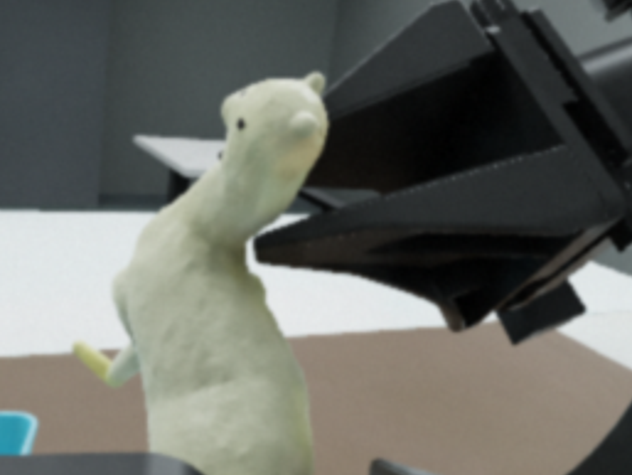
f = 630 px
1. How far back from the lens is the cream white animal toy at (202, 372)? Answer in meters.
0.143
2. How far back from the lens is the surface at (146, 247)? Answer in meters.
0.153
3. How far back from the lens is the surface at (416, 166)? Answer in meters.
0.215
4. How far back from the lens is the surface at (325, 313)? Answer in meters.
0.937
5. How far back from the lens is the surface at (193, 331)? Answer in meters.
0.145
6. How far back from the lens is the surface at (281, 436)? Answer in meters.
0.140
